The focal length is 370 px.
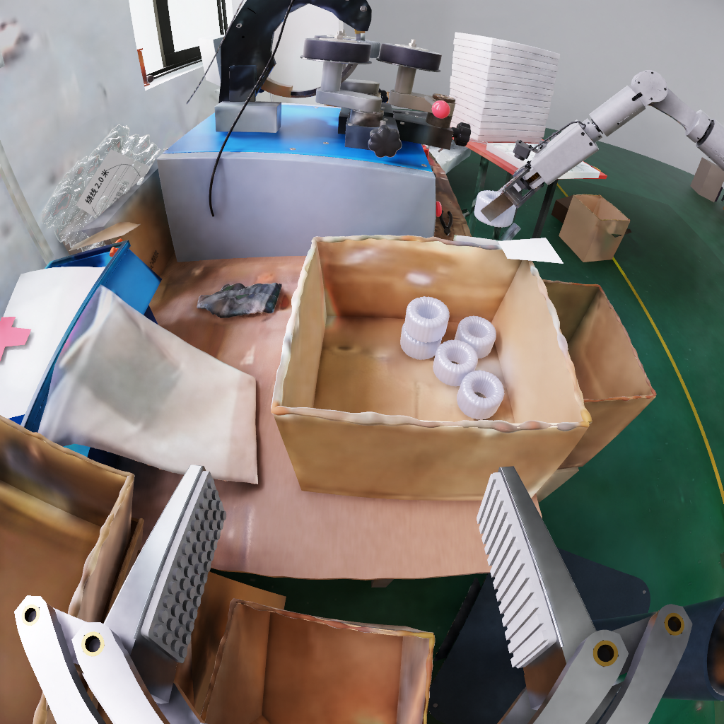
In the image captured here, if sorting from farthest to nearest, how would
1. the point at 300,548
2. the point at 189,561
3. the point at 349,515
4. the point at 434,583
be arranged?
the point at 434,583, the point at 349,515, the point at 300,548, the point at 189,561

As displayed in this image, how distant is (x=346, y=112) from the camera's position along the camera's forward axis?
718mm

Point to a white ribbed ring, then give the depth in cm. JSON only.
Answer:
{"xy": [435, 315], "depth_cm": 56.3}

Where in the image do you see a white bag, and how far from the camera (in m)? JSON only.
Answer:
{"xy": [197, 406], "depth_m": 0.450}

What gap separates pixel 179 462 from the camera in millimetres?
396

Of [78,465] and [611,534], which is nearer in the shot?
[78,465]

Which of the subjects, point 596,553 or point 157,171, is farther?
point 596,553

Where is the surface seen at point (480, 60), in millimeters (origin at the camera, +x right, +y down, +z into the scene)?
(453, -1154, 1046)

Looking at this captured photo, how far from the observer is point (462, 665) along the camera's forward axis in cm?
63.9

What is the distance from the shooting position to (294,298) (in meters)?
0.42

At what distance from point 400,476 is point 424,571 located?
0.13 meters

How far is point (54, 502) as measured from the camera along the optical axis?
0.30m

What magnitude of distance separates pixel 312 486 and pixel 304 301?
23.2 centimetres

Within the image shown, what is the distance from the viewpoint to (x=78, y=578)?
24.7 centimetres

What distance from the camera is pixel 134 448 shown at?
359 millimetres

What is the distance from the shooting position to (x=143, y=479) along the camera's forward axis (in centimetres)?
45.9

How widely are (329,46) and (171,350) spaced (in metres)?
0.59

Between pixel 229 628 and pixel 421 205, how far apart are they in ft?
2.47

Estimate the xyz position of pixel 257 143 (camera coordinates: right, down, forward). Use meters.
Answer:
(-0.209, -0.440, 0.639)
